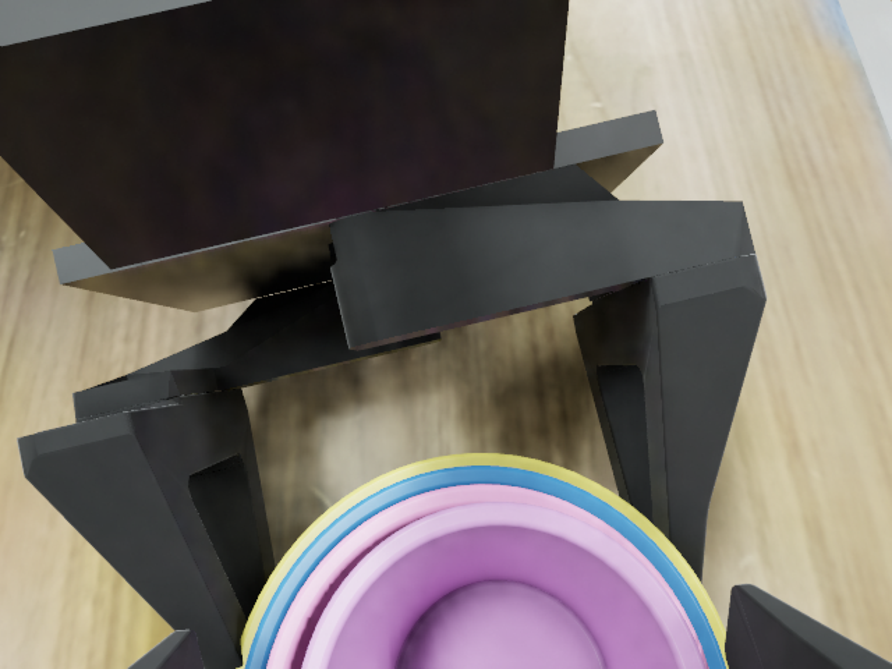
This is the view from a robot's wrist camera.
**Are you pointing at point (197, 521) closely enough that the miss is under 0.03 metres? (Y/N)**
N

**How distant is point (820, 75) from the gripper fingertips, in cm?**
21.6 centimetres

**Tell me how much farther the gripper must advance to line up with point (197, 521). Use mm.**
22 millimetres

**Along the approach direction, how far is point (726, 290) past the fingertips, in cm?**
2.6 centimetres

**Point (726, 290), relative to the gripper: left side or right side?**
right

